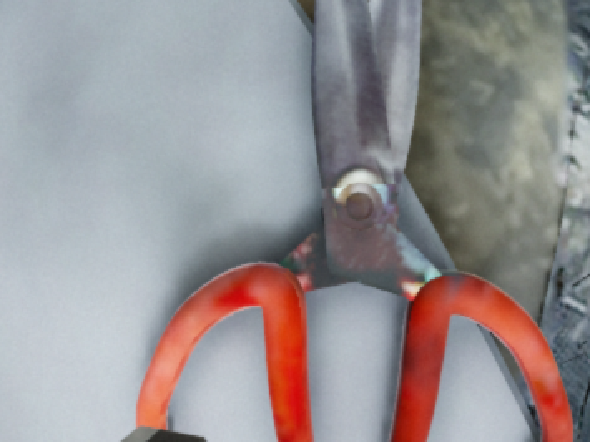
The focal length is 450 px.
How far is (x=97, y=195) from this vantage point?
0.147 m

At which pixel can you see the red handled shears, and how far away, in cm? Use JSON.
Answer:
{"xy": [373, 137], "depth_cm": 12.0}

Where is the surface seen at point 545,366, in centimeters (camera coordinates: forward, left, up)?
(10.6, -6.9, -3.9)

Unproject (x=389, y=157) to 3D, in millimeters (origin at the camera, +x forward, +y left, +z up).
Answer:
(121, -26, 18)

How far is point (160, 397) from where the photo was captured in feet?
0.418

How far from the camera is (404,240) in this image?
0.384 feet

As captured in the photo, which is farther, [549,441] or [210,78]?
[210,78]

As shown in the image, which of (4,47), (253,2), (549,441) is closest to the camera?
(549,441)

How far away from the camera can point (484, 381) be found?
123 mm

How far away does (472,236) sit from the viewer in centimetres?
17.7

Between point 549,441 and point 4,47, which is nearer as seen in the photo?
point 549,441

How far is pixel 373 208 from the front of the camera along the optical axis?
0.117 meters

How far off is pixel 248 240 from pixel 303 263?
2.1 cm

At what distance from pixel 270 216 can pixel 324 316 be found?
34 mm

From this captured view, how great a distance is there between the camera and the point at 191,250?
14.0 centimetres

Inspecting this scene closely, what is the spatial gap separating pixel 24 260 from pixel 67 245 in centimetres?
2.3

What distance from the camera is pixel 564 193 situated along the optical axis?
0.170 metres

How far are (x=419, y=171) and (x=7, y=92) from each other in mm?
176
